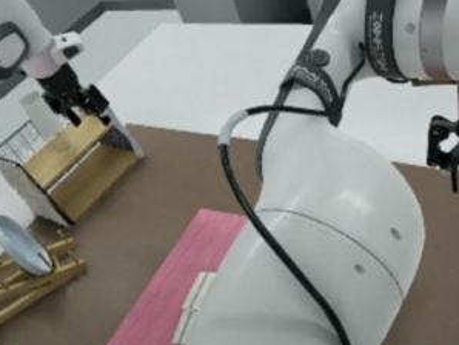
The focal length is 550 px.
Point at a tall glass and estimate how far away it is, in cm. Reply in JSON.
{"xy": [37, 108], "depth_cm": 145.6}
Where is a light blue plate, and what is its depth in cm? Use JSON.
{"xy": [16, 234], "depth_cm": 141.3}
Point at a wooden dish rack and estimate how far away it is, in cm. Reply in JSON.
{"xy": [67, 274], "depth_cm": 138.7}
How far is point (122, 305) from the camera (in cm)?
128.3
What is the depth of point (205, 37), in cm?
213.7
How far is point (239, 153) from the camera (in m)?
1.552
